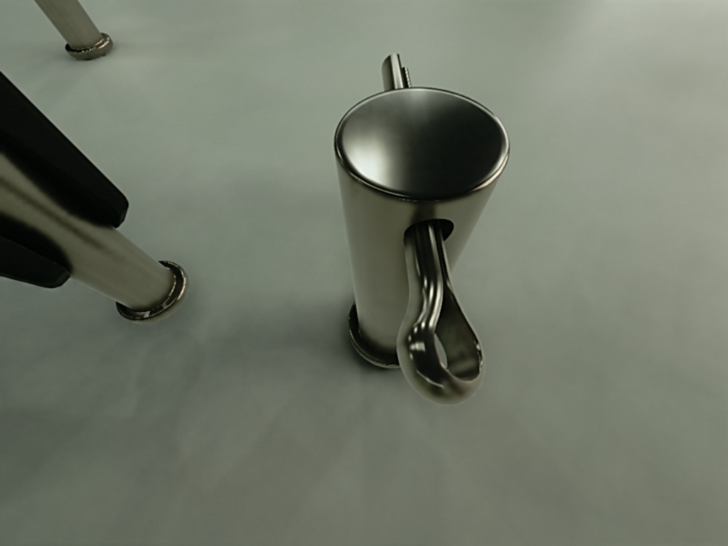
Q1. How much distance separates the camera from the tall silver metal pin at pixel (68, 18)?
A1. 15.8 cm

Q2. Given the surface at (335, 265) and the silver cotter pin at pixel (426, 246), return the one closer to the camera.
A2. the silver cotter pin at pixel (426, 246)

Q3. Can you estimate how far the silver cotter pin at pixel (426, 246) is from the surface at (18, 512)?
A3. 11.4 cm

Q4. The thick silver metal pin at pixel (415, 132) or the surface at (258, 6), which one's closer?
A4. the thick silver metal pin at pixel (415, 132)

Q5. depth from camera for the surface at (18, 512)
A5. 6.8 cm

